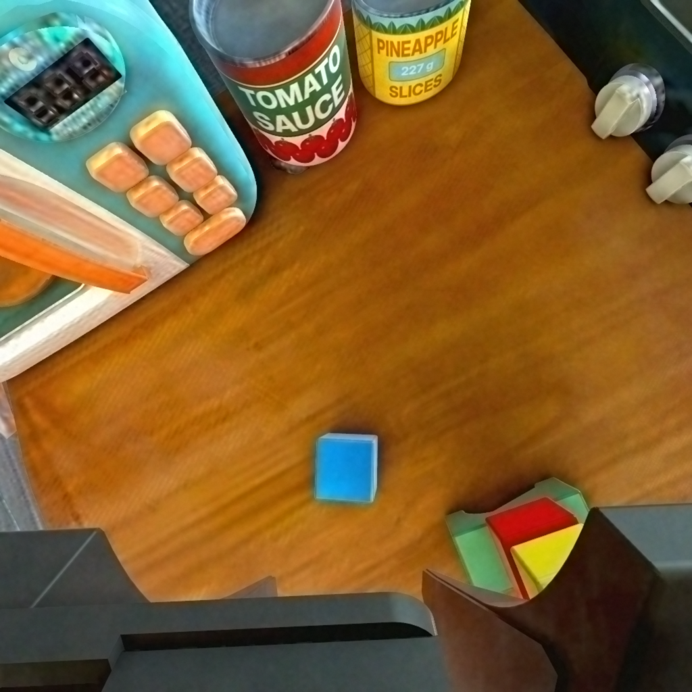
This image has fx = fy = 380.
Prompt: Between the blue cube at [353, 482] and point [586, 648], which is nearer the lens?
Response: point [586, 648]

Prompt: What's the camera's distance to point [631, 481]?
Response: 0.198 m

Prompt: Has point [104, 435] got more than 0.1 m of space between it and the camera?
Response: yes

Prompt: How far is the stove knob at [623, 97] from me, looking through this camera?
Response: 0.194 m

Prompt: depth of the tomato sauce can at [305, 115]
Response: 0.202 m

